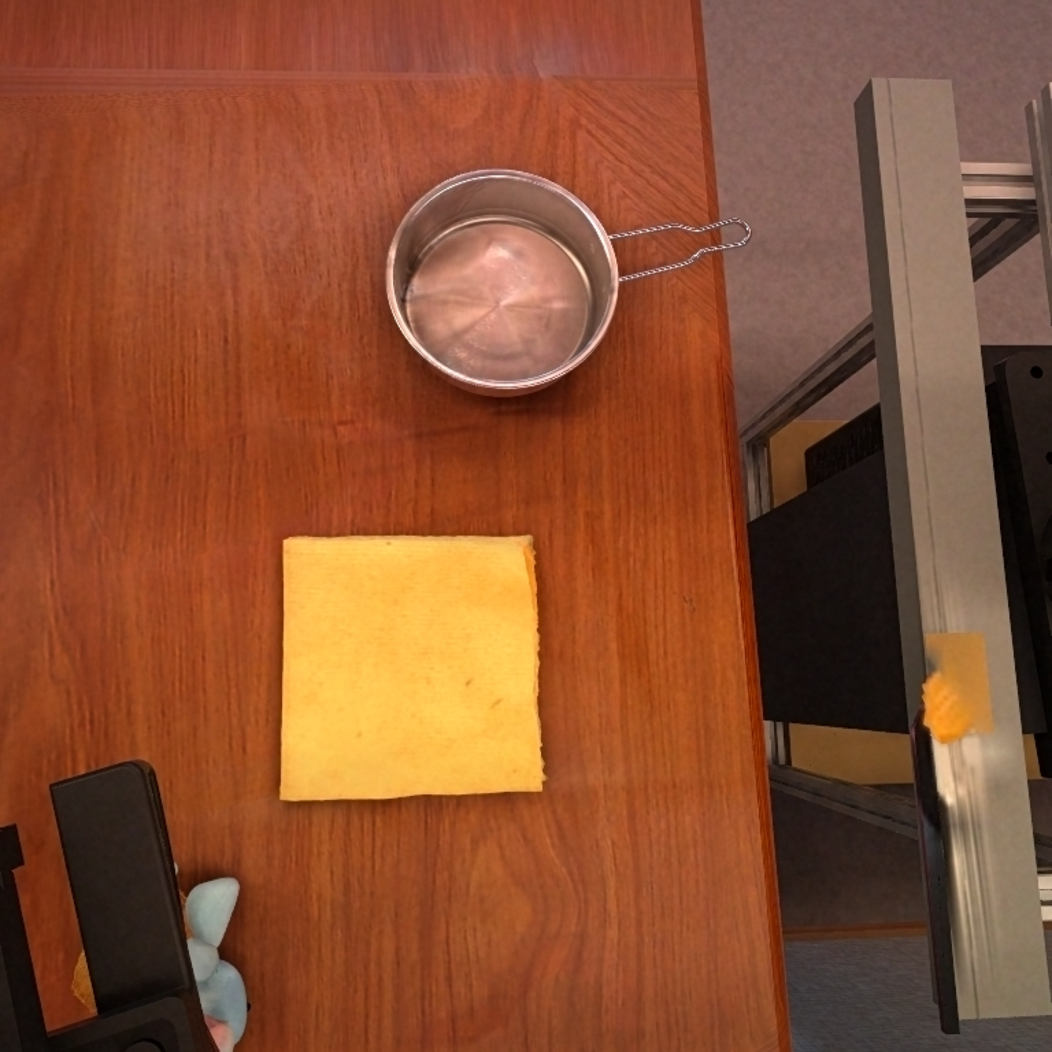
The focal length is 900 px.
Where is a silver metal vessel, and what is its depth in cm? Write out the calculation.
Pixel: (466, 280)
Opposite edges: (495, 168), (609, 326)
Apparent span = sqrt((609 - 495)**2 + (326 - 168)**2) = 195 px
Actual span ~ 8.5 cm
Distance = focal length * actual span / apparent span = 900 * 8.5 / 195 = 39.2 cm
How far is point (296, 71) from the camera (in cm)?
41.8
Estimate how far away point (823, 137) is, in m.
1.16
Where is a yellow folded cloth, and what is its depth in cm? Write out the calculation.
Pixel: (402, 703)
Opposite edges: (412, 535), (414, 795)
Apparent span = sqrt((414 - 412)**2 + (795 - 535)**2) = 260 px
Actual span ~ 10.5 cm
Distance = focal length * actual span / apparent span = 900 * 10.5 / 260 = 36.3 cm
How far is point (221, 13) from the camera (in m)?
0.42
